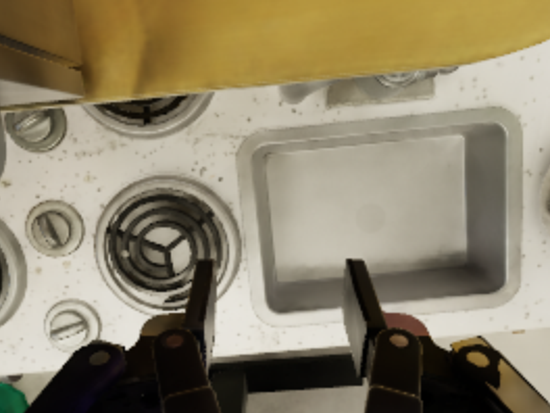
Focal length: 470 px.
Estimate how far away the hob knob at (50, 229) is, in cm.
43.4
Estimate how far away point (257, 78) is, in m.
0.174
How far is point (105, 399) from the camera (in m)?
0.120
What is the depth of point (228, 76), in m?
0.174
